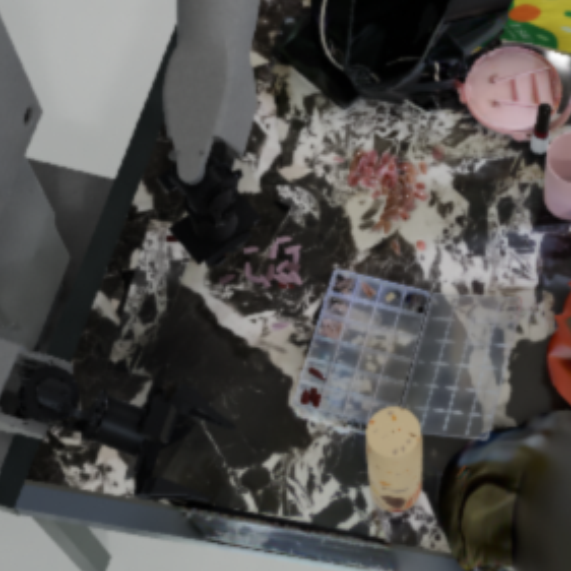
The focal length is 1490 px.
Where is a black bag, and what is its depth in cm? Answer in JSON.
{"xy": [466, 1], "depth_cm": 214.3}
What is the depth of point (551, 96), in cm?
215.7
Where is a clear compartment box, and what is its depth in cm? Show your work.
Position in the image: (362, 389)
Opposite edges: (313, 340), (505, 371)
Apparent span = sqrt((505 - 313)^2 + (371 - 340)^2) = 194 px
Real span ≈ 26.9 cm
Distance from the camera = focal length * real span / apparent span = 1490 * 26.9 / 194 = 206.6 cm
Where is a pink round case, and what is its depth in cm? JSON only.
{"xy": [521, 82], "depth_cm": 216.8}
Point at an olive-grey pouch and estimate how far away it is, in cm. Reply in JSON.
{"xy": [559, 502], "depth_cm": 186.0}
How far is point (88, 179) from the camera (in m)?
2.402
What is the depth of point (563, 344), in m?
1.970
